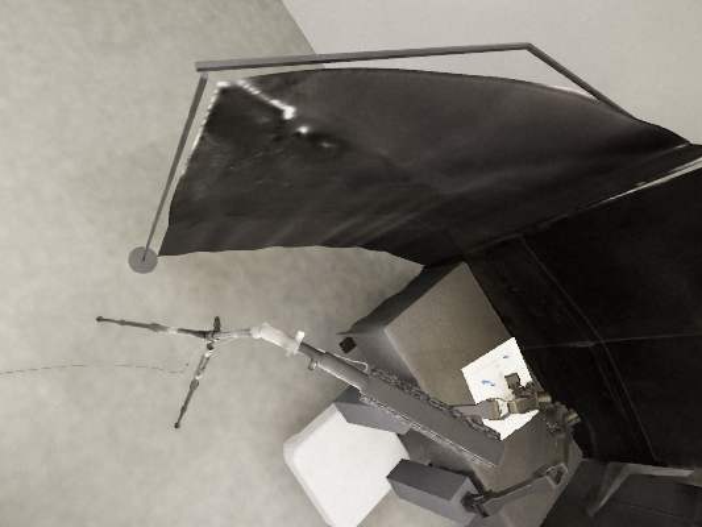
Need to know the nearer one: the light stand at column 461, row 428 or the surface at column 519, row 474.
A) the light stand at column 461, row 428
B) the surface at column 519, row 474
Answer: A
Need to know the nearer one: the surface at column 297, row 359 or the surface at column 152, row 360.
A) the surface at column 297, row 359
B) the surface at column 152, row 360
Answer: B
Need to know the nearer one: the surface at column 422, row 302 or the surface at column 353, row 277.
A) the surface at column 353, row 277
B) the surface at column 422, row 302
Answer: B
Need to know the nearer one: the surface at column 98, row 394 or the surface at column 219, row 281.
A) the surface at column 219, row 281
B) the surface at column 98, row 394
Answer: B
